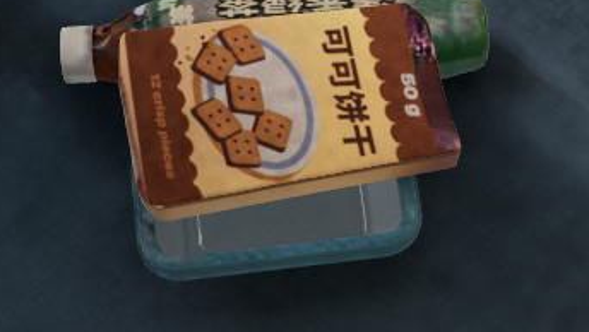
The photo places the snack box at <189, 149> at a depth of 82.8 cm.
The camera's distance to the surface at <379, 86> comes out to 84.3 cm.
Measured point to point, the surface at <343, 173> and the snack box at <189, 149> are 7.7 cm apart.
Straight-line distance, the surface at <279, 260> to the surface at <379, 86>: 10.0 cm.
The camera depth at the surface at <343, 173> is 82.6 cm.
